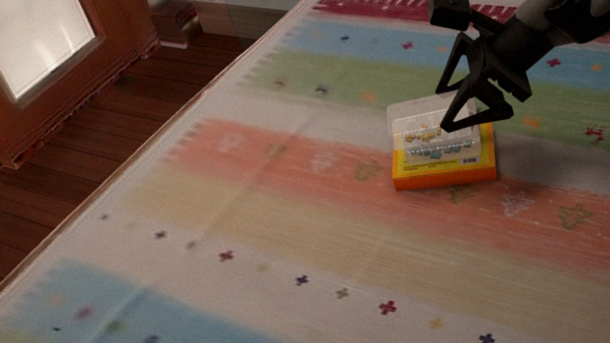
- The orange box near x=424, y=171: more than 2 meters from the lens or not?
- no
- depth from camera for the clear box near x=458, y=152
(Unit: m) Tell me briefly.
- Approximately 1.094 meters.
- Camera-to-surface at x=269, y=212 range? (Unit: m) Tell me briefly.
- 1.154 meters or so.
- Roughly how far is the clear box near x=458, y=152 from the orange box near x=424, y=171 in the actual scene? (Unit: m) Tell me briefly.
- 0.048 meters or so.
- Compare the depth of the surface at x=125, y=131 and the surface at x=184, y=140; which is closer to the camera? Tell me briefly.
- The surface at x=184, y=140.
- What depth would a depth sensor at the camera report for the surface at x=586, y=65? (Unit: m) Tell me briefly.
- Depth: 1.221 meters.
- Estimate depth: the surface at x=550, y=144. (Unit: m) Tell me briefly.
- 1.116 meters or so.
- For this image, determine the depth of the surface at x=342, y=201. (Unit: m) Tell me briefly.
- Roughly 1.134 meters.
